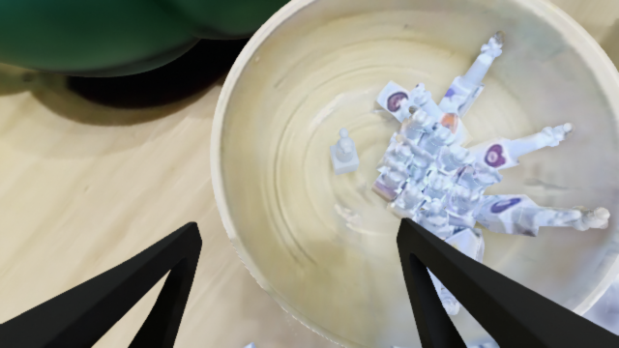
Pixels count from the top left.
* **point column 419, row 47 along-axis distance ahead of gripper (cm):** 19.5
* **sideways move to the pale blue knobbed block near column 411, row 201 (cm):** right 8.6
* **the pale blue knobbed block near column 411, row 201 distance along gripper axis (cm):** 7.6
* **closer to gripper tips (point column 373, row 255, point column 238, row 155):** point column 238, row 155
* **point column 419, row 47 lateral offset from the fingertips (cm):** right 11.4
